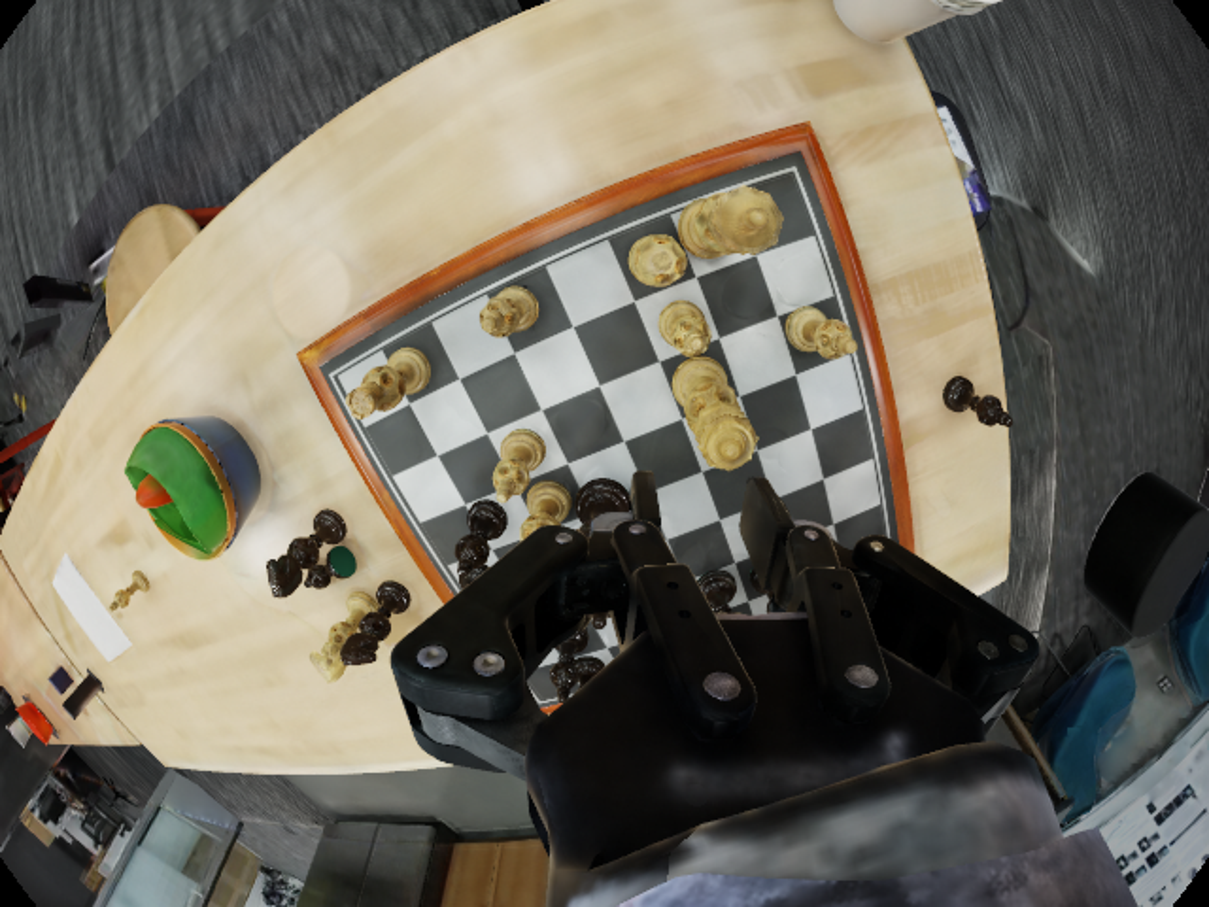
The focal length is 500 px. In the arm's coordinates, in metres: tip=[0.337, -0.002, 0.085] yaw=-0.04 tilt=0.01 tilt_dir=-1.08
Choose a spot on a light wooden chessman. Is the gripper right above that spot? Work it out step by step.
Light wooden chessman: pixel (503, 318)
Where the gripper would land: (660, 390)
Gap right in the image ≈ -0.086 m
Gap up in the image ≈ 0.048 m
Image right, in the arm's axes = (cos(yaw), sin(yaw)) = (cos(-0.04), sin(-0.04)) = (0.999, -0.040)
Image up, in the arm's axes = (-sin(yaw), cos(yaw)) = (0.040, 0.999)
Move = gap right * image right + gap up * image up = -0.086 * (0.999, -0.040) + 0.048 * (0.040, 0.999) = (-0.084, 0.051) m
Target = tip + move = (0.337, -0.002) + (-0.084, 0.051) = (0.253, 0.049) m
Length of the move = sqrt((-0.084)^2 + 0.051^2) = 0.098 m
Lined up (within 0.02 m)? 0.098 >= 0.02, so no
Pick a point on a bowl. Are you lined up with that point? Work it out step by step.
Bowl: pixel (155, 458)
Where the gripper would land: (660, 390)
Gap right in the image ≈ -0.375 m
Gap up in the image ≈ -0.048 m
Image right, in the arm's axes = (cos(yaw), sin(yaw)) = (cos(-0.04), sin(-0.04)) = (0.999, -0.040)
Image up, in the arm's axes = (-sin(yaw), cos(yaw)) = (0.040, 0.999)
Move = gap right * image right + gap up * image up = -0.375 * (0.999, -0.040) + (-0.048) * (0.040, 0.999) = (-0.377, -0.033) m
Target = tip + move = (0.337, -0.002) + (-0.377, -0.033) = (-0.040, -0.035) m
Length of the move = sqrt((-0.377)^2 + (-0.033)^2) = 0.378 m
Lined up (within 0.02 m)? 0.378 >= 0.02, so no
